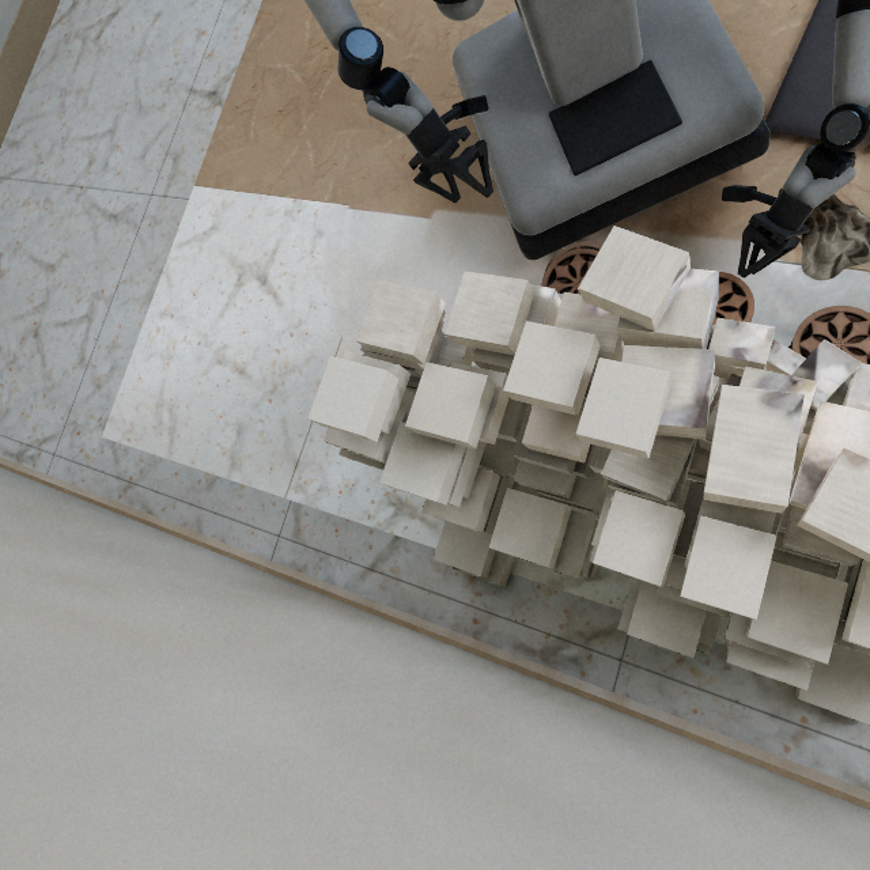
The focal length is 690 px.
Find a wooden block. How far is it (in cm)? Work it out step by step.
Position in the image: (617, 420)
Edges: (611, 448), (636, 365)
Apparent size = √((636 - 611)² + (448 - 365)²) = 87 px
Physical size ≈ 10.3 cm
Depth = focal length × physical size / apparent size = 690 × 10.3 / 87 = 81.7 cm
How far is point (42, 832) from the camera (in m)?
0.351
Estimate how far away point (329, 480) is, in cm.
153.0
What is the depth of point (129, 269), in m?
1.917
